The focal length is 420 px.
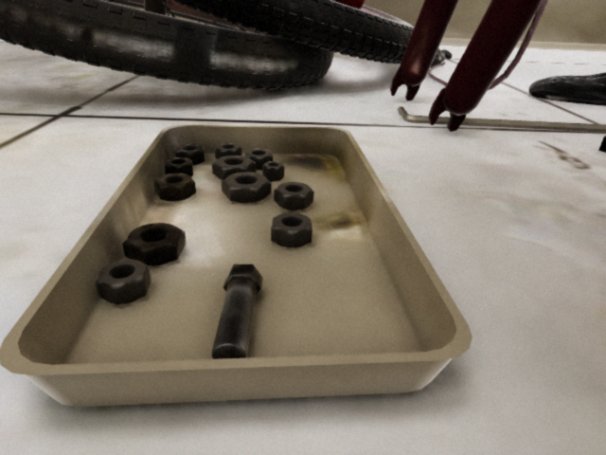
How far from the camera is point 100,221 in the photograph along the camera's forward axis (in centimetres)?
13.0

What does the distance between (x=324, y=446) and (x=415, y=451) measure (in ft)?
0.061

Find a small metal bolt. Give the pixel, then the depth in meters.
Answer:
[233,320], 0.102 meters

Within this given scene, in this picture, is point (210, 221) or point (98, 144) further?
point (98, 144)

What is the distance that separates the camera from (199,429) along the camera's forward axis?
0.088 meters

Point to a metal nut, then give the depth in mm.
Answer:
(130, 277), 117 mm

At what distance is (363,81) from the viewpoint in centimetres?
45.5

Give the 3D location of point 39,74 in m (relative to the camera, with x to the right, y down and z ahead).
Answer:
(-0.269, -0.156, 0.425)

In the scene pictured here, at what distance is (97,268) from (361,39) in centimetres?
32.4

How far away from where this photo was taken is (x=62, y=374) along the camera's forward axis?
80 millimetres

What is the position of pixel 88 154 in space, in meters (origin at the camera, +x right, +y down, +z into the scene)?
(-0.118, -0.040, 0.228)

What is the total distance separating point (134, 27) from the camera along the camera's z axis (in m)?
0.288

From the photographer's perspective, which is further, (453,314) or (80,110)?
(80,110)

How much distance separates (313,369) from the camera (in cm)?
8.5

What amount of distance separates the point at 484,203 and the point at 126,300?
156mm

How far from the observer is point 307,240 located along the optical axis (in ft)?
0.484

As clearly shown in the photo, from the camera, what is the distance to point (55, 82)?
39.1cm

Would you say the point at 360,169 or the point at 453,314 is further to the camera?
the point at 360,169

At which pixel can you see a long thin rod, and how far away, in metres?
(574, 127), 0.306 metres

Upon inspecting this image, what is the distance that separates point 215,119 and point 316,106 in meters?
0.091
